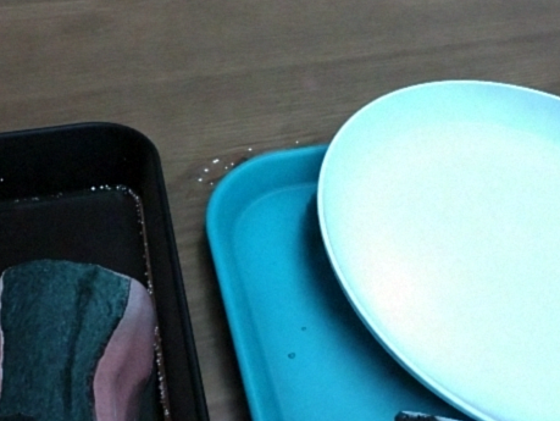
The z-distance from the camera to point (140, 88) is 29.6 cm.
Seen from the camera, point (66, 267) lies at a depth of 15.6 cm.
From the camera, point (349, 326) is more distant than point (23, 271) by 3.1 cm.
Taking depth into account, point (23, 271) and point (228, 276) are 7.4 cm apart.
